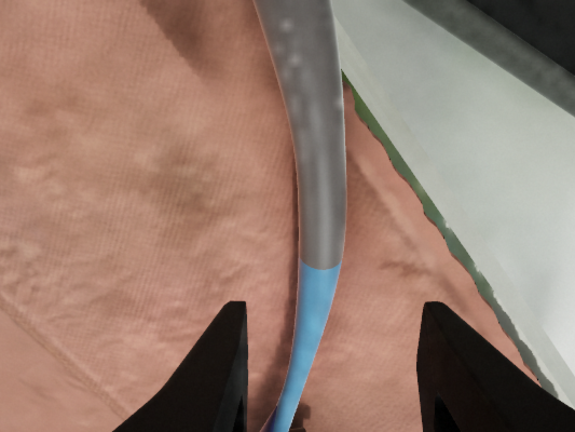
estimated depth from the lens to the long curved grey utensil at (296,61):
0.12 m
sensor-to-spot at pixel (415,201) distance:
0.15 m
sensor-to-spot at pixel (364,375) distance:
0.18 m
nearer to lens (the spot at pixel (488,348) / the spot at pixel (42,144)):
the spot at pixel (488,348)
